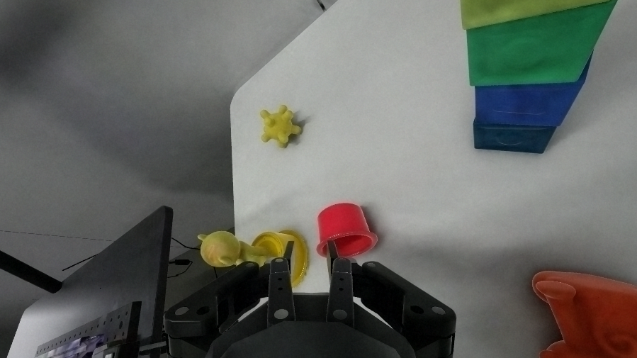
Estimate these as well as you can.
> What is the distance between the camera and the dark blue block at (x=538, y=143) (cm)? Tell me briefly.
I'd say 20.9 cm.
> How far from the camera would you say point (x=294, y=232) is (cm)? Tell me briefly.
Maybe 34.9 cm.
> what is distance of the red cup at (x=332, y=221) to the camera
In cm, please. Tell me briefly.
25.2 cm or so.
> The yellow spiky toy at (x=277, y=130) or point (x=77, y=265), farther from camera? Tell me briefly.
Point (x=77, y=265), it's more distant.
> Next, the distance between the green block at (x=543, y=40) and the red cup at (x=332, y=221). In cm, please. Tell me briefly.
About 20.2 cm, straight-line.
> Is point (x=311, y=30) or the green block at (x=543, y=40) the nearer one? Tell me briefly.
The green block at (x=543, y=40) is closer to the camera.
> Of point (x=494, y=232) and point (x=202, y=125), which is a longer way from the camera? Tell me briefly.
I'd go with point (x=202, y=125).
